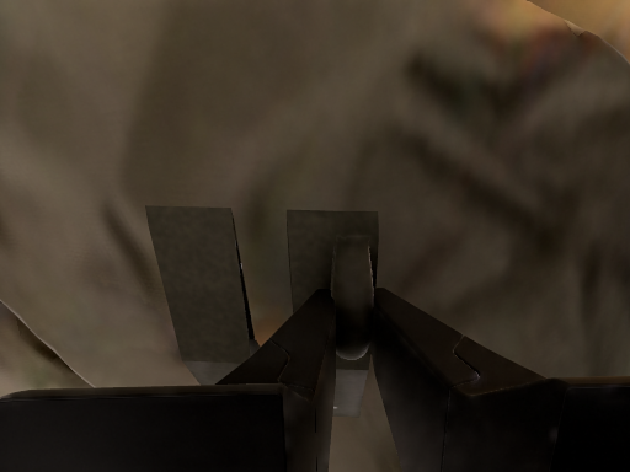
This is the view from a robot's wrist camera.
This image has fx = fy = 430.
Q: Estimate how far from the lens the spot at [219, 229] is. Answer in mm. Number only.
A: 104
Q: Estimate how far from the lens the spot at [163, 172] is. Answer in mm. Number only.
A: 165
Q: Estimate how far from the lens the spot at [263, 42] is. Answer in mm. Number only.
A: 138
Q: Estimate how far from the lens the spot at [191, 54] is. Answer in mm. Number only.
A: 140
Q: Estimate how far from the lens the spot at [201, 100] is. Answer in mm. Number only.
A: 148
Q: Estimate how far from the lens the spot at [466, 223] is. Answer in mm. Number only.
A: 157
